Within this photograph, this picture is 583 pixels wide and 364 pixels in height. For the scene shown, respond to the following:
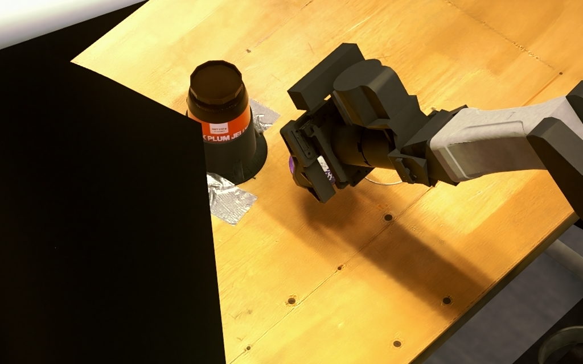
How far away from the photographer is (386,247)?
258.7cm

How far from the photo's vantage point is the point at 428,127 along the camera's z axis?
2.360m

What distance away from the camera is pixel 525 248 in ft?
8.467

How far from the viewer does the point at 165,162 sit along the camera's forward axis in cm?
118.4

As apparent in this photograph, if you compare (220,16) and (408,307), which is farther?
(220,16)

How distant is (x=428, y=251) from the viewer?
8.472 ft

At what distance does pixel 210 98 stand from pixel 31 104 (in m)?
1.354

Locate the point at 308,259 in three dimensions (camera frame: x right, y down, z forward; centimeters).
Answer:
(1.9, 8.8, 258.1)

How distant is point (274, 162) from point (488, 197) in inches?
10.08

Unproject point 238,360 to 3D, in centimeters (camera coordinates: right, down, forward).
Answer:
(-5.8, 19.8, 250.3)

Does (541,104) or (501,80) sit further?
(501,80)

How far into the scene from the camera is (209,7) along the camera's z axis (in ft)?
9.227

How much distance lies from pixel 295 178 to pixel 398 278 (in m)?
0.163

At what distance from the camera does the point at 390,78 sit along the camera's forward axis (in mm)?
2359

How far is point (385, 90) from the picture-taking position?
7.729 feet

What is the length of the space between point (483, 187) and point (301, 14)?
344mm

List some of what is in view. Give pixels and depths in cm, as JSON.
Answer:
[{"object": "dark jar", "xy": [224, 87], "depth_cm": 257.2}, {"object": "tape roll", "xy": [569, 335], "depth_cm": 251.0}, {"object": "black cylindrical holder", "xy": [232, 159], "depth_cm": 262.8}]

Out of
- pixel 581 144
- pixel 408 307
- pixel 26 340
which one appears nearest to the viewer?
pixel 26 340
